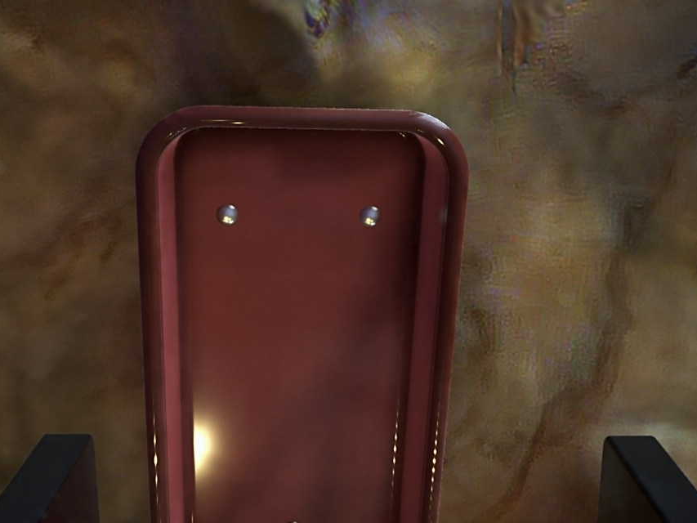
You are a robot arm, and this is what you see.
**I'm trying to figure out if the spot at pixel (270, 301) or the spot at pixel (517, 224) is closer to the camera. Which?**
spot at pixel (270, 301)

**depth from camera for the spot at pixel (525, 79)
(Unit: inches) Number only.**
7

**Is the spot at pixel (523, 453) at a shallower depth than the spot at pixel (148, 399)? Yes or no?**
no

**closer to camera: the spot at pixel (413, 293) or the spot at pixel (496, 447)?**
spot at pixel (413, 293)

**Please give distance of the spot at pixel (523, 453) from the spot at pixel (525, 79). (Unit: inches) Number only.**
3

